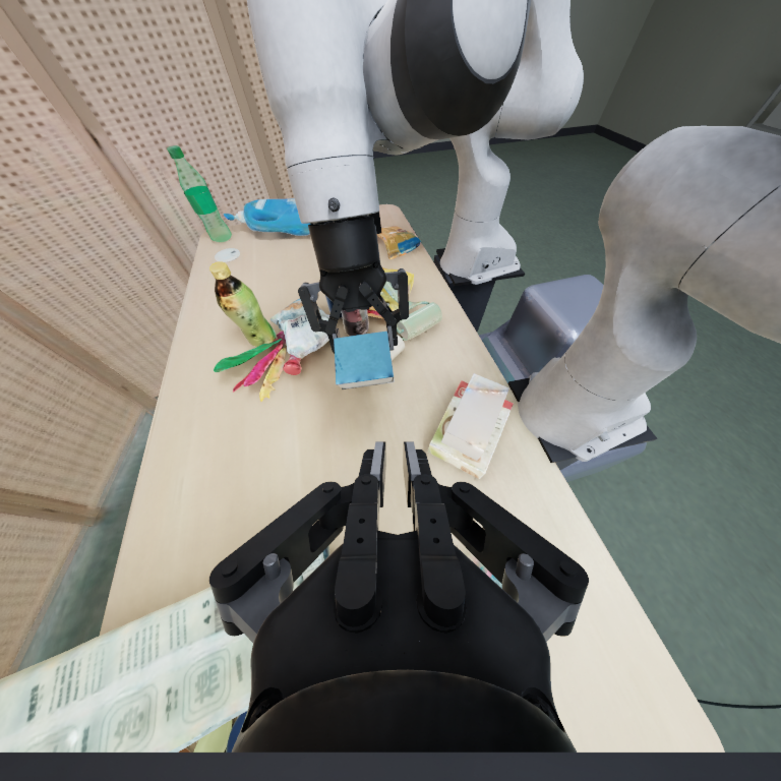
<question>Is the blue box near column 353, row 360 sitting left or right of the fingertips?</question>
<answer>Left</answer>
<question>whats the distance gripper tips -> the white box near column 478, row 409
A rough figure will do.</question>
<answer>0.29 m</answer>
<question>Say how the jaws should travel, in their own frame, to arrive at the surface at column 644, row 246. A rough figure will do.</question>
<answer>0.24 m to the right / 0.15 m up / 0.14 m forward</answer>
<question>Which is the shorter reach from the fingertips, the surface at column 478, row 114 or the surface at column 252, row 458?</question>
<answer>The surface at column 478, row 114</answer>
